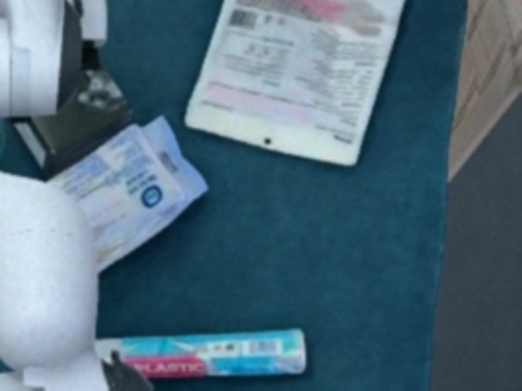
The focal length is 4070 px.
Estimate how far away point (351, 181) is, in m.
4.577
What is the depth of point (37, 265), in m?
3.707
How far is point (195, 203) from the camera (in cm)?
456.2
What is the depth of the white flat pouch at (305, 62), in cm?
461.1
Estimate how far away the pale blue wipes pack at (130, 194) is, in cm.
450.9
